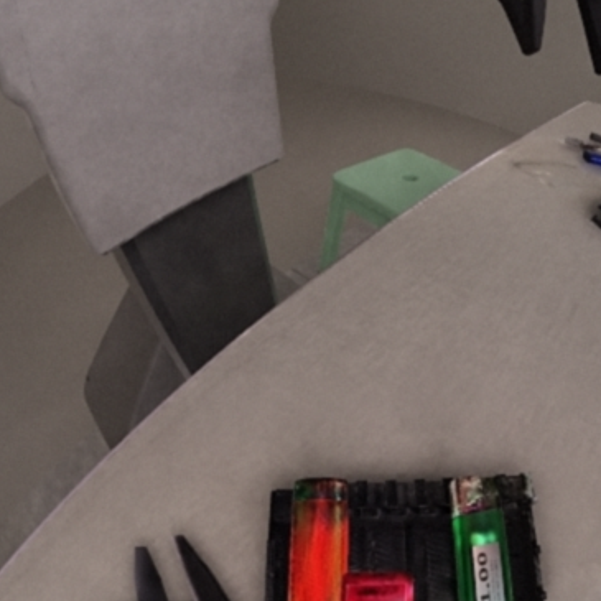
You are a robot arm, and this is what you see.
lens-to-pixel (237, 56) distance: 0.229 m
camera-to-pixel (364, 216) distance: 0.883 m
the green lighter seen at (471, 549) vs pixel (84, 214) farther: Pixel (84, 214)
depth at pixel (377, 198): 0.819 m
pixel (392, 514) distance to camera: 0.136 m
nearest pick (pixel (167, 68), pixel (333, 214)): Pixel (167, 68)
